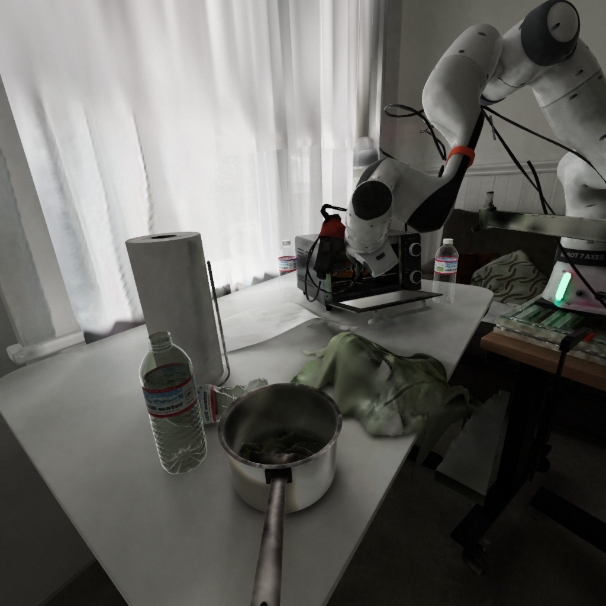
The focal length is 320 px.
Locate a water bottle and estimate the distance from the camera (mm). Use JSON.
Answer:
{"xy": [184, 450], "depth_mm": 413}

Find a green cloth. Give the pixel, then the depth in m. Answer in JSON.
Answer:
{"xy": [371, 386], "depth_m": 0.548}

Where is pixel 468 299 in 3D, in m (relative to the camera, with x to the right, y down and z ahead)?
(0.530, -0.012, 1.019)

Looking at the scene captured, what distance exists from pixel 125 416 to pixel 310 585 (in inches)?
15.84

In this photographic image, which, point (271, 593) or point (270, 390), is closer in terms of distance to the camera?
point (271, 593)

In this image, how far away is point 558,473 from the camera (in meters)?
1.261

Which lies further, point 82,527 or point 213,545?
point 82,527

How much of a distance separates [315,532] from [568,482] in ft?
4.587

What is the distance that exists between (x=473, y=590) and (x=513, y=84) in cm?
130.3

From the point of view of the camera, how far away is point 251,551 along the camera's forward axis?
334mm

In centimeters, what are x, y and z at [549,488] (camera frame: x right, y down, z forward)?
(92.6, 69.7, 120.0)

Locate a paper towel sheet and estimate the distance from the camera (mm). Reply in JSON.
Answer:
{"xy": [250, 327], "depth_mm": 849}

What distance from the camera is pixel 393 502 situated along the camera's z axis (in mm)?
1173

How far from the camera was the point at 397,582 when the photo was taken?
939 millimetres

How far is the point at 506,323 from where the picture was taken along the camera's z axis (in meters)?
0.758

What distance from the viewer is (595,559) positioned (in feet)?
3.188

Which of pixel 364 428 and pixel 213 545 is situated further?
pixel 364 428

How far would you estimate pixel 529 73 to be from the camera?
63.7 centimetres

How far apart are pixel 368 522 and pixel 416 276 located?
0.802 m

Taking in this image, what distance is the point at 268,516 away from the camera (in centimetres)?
27.4
